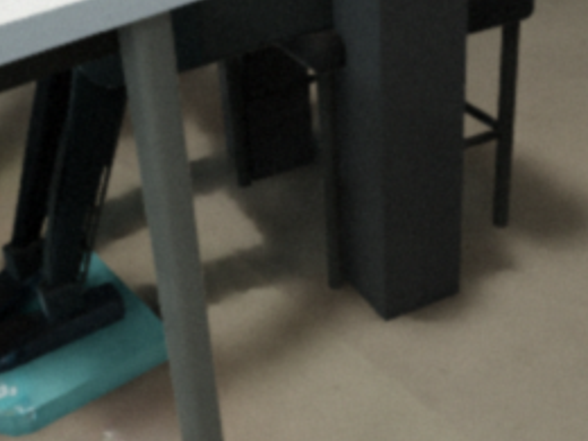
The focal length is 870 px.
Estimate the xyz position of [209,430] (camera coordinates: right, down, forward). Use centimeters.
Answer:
(-7.6, 18.3, 79.4)

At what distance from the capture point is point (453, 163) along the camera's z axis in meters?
1.296

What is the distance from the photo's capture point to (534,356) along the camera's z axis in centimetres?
131.4

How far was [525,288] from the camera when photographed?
1.443 m

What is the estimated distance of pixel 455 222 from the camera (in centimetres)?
135.8

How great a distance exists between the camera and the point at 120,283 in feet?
4.767

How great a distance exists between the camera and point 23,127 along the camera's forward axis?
204.6 centimetres

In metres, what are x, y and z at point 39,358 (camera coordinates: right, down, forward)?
(-0.380, 0.202, 1.314)

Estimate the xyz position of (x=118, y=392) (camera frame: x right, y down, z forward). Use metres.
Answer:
(-0.258, 0.248, 1.302)

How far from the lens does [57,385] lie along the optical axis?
1.265m

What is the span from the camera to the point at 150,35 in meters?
0.593

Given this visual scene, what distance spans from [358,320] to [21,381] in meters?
0.516

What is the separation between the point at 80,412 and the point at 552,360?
685 millimetres

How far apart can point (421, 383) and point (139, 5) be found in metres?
0.860

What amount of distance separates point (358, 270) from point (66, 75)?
0.554 metres

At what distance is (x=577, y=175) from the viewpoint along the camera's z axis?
1.718 m
